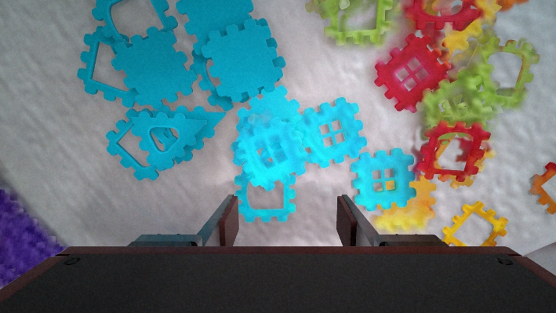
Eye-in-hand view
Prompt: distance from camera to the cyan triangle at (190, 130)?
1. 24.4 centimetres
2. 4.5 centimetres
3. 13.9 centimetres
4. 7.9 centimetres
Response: 1

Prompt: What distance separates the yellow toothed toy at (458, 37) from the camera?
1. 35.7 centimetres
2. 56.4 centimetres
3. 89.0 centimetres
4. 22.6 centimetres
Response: 4

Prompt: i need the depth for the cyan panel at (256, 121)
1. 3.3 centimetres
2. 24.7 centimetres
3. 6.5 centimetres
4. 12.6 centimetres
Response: 2

